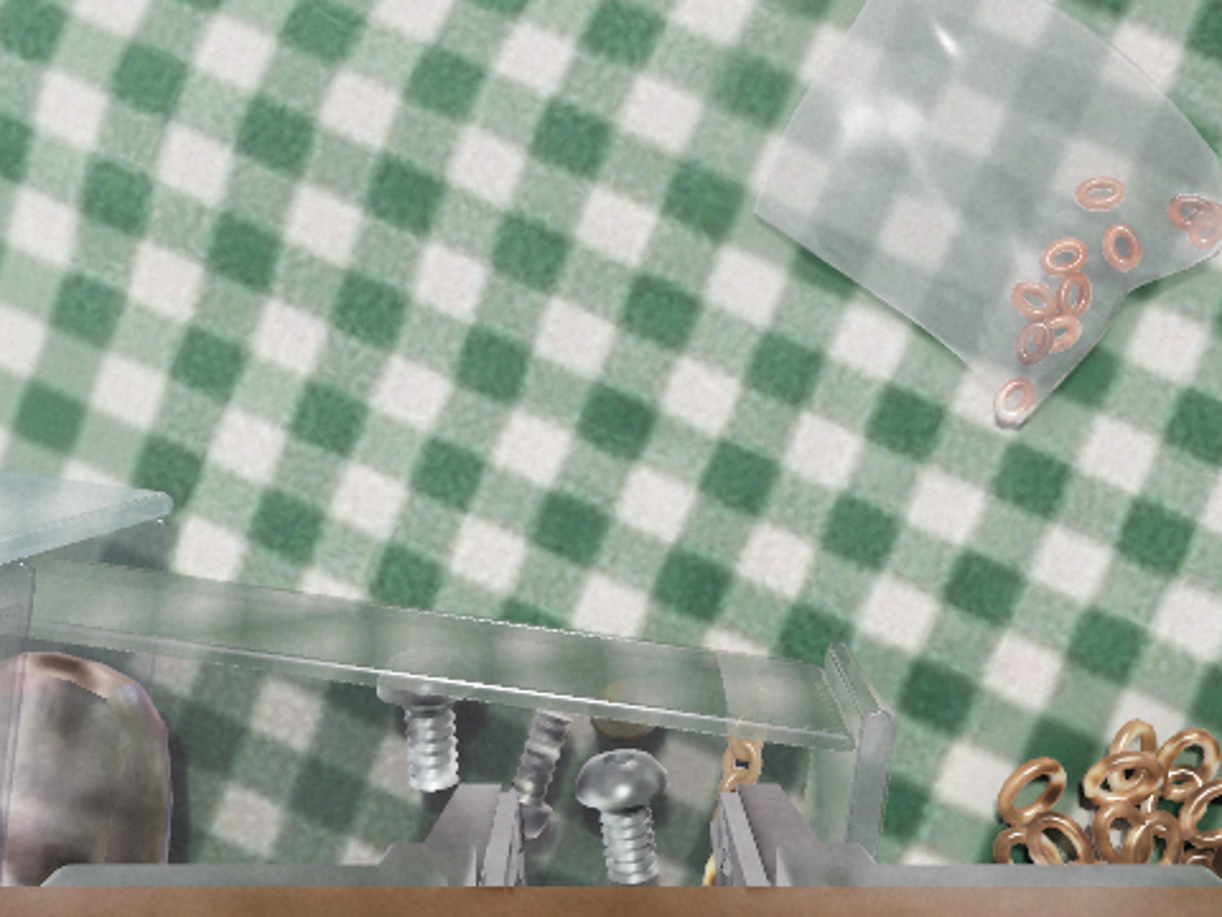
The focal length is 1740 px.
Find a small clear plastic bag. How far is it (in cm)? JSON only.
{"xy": [999, 199], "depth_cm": 20.7}
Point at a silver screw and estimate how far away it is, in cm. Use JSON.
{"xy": [612, 780], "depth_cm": 20.3}
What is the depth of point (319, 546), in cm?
21.8
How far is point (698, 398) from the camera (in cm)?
21.5
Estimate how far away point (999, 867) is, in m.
0.118
